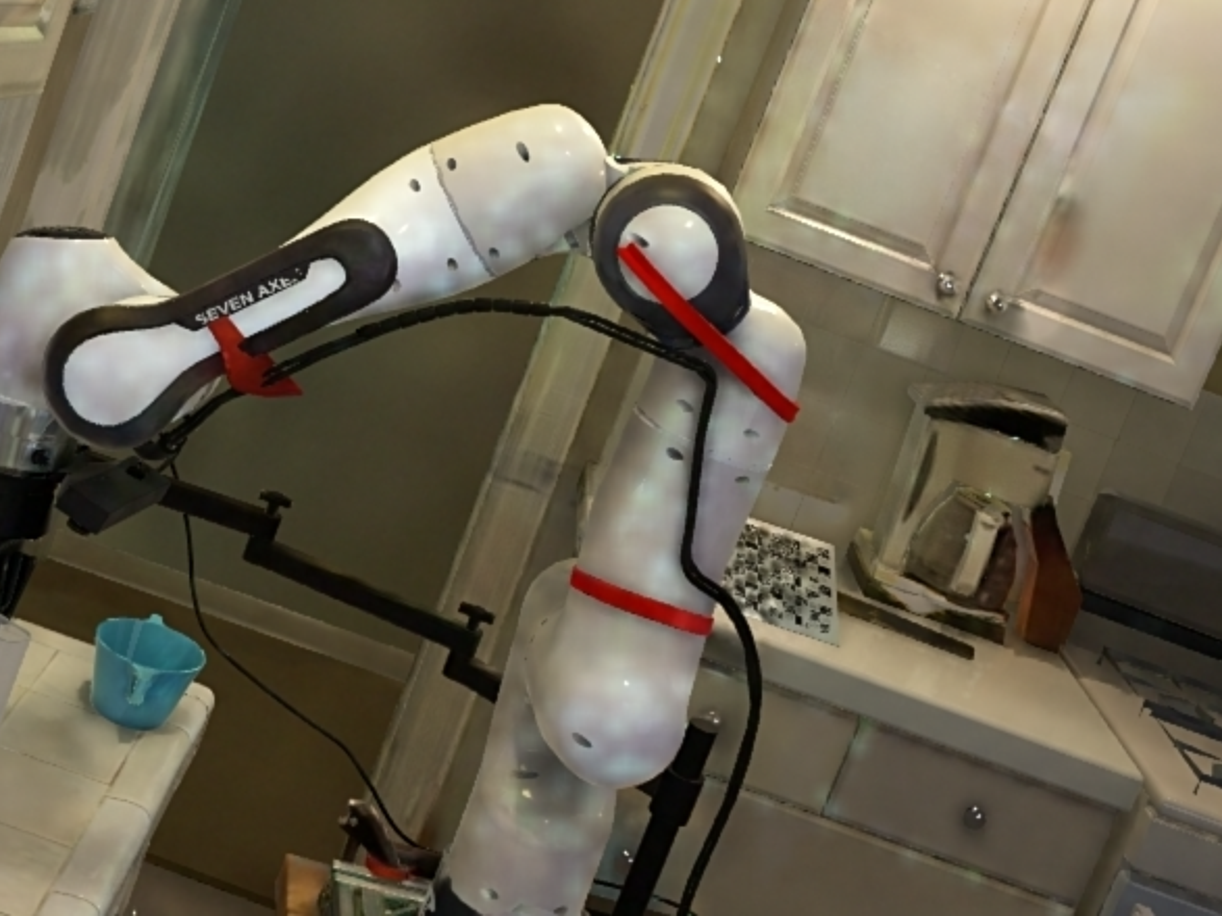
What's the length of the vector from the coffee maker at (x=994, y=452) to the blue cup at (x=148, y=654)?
About 5.3 ft.

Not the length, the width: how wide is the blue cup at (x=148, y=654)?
About 0.3 ft.

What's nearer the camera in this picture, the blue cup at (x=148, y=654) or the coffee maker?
The blue cup.

